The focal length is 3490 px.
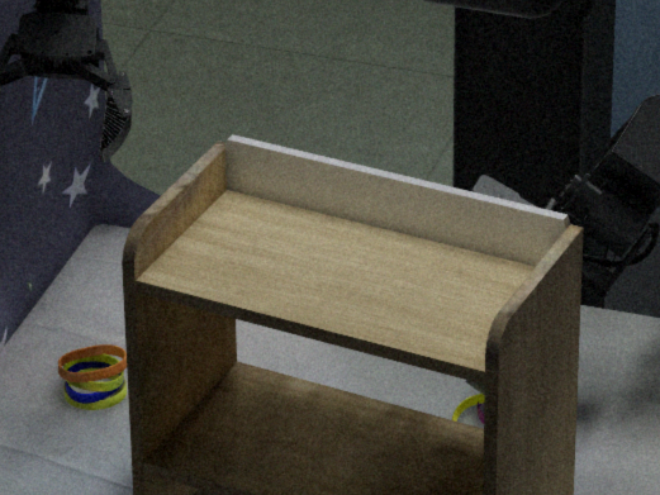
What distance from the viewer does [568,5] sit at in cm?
376.8

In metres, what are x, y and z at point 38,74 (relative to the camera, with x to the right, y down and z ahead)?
(-0.297, -0.177, 3.577)

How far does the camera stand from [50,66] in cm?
357.0

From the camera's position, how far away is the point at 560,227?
337.7cm

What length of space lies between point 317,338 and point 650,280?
1.244 metres

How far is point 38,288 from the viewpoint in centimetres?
397.8

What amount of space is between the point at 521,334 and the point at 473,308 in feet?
0.270

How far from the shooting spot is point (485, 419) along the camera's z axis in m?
3.288

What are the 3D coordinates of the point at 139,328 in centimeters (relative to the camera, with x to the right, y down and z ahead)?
(-18.7, 8.0, 343.9)

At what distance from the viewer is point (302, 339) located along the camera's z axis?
3.892 m

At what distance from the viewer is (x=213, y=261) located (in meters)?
3.431

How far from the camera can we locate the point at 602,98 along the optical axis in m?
3.985

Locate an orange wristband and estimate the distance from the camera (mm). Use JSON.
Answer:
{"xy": [95, 375], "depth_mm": 3764}
